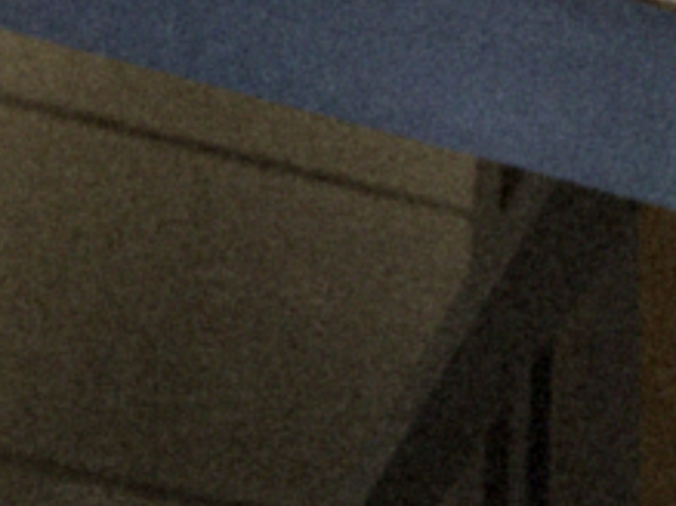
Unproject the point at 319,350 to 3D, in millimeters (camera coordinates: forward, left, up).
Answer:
(1262, 13, -71)

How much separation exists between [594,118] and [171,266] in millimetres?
1079

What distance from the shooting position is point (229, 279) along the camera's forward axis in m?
1.278

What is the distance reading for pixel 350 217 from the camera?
1340 mm

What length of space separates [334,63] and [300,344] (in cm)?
106.5

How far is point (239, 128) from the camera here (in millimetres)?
1363

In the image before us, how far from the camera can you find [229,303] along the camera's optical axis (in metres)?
1.265

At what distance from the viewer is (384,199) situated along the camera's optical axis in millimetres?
1360

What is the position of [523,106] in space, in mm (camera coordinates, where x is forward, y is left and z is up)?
(202, -21, 17)

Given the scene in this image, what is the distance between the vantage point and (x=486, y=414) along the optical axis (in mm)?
911

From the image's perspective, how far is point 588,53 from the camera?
0.194m

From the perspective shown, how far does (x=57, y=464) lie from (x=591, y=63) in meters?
0.996

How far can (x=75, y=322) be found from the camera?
1.222 meters

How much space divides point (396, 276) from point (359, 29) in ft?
3.695

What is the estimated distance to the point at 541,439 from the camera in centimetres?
99.3

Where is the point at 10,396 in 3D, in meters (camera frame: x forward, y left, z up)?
(1.174, 0.222, -0.097)

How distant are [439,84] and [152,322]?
1.050m
